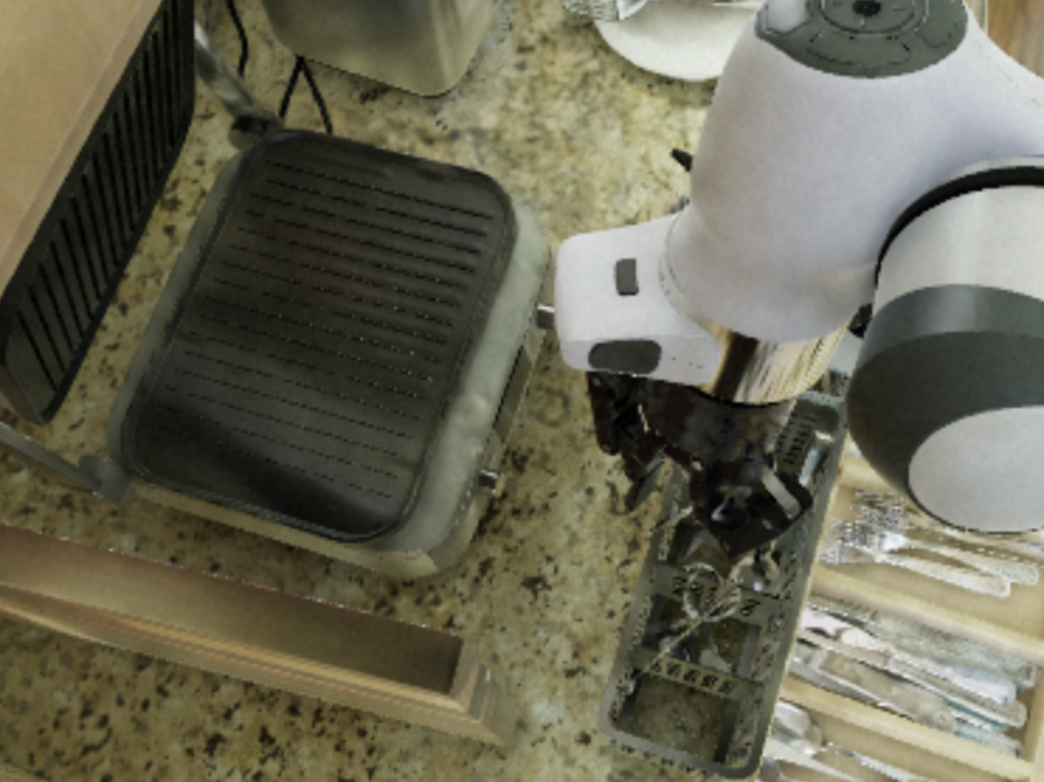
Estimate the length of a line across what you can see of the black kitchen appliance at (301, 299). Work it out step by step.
True size ~ 30.7 cm
Opposite edges: (186, 511), (385, 146)
Size in pixels = sqrt((385 - 186)**2 + (511 - 146)**2) = 416 px
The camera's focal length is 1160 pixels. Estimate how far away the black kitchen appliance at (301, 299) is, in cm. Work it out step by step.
Distance = focal length * true size / size in pixels = 1160 * 30.7 / 416 = 85.6 cm
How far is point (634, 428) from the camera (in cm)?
66.1
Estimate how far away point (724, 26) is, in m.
0.982
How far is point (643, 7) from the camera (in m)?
0.994
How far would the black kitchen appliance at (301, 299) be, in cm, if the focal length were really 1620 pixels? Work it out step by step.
Distance = focal length * true size / size in pixels = 1620 * 30.7 / 416 = 119.6 cm
